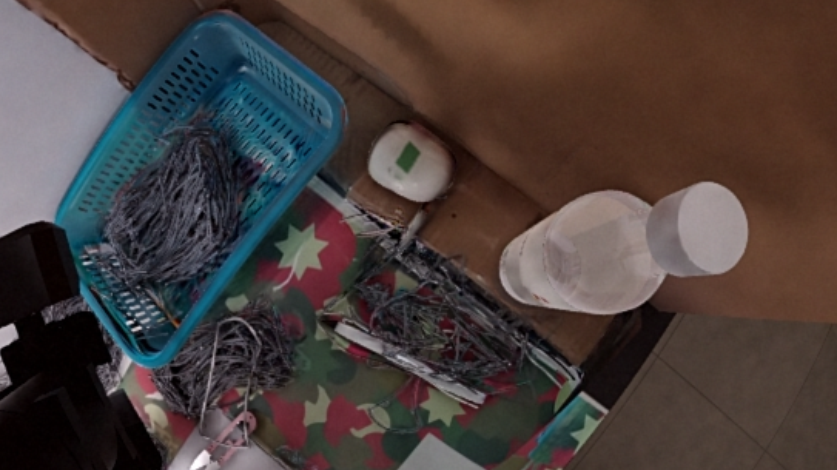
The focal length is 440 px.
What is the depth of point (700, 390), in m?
1.108
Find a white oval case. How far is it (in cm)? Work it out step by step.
Pixel: (395, 154)
Edges: (376, 138), (450, 187)
Apparent size = √((450 − 376)² + (187 − 138)²) = 89 px
Actual size ≈ 7.6 cm
Distance = focal length × actual size ÷ apparent size = 440 × 7.6 ÷ 89 = 37.6 cm
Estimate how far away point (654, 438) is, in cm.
109.8
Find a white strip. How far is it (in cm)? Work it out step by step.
Pixel: (376, 347)
Edges: (323, 319), (430, 372)
Apparent size = √((430 − 323)² + (372 − 319)²) = 119 px
Actual size ≈ 10.8 cm
Distance = focal length × actual size ÷ apparent size = 440 × 10.8 ÷ 119 = 39.9 cm
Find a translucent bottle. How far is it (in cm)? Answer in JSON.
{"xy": [594, 253], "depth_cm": 17.8}
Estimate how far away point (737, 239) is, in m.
0.116
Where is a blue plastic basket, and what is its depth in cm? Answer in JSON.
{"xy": [231, 68], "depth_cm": 40.1}
